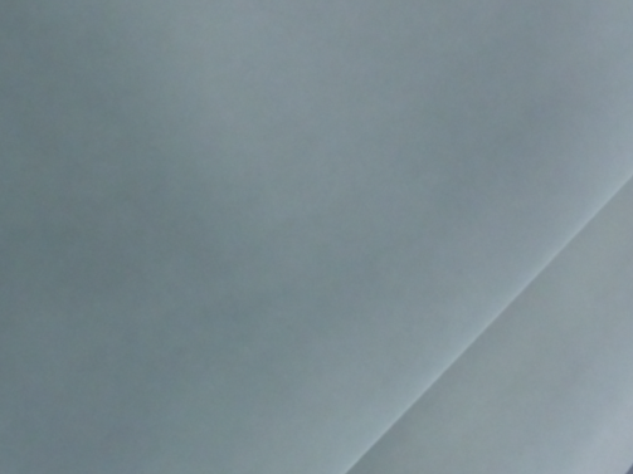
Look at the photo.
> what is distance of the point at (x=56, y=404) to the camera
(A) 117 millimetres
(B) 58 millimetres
(A) 117 millimetres
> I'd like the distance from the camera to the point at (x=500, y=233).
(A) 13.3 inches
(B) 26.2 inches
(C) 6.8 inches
(C) 6.8 inches
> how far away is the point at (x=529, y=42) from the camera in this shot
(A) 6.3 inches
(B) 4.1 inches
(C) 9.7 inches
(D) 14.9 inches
(A) 6.3 inches
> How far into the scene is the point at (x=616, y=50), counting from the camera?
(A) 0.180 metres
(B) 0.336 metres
(A) 0.180 metres
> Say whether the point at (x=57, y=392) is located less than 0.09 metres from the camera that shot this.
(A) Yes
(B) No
(B) No
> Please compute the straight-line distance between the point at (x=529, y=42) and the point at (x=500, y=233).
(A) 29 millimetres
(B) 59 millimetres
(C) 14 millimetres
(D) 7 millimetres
(A) 29 millimetres
